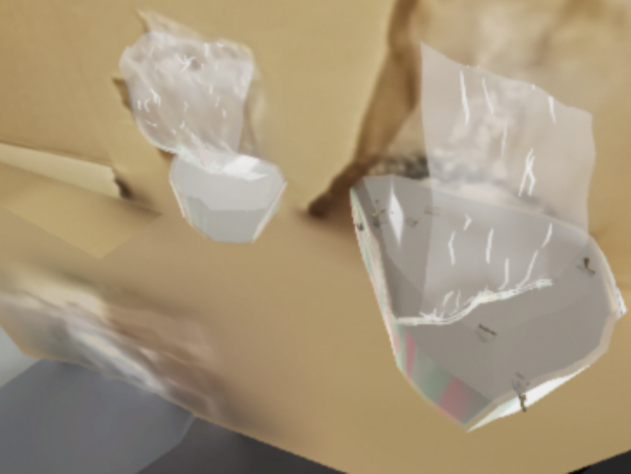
deeper of the translucent plastic bag at pixel (66, 433) and the large cardboard box at pixel (85, 211)	The translucent plastic bag.
farther from viewpoint the spot at (42, 176) vs the spot at (118, 395)	The spot at (118, 395).
deeper of the spot at (16, 181) and the spot at (61, 454)	The spot at (61, 454).
estimated depth of the spot at (374, 214)	26.2 cm.
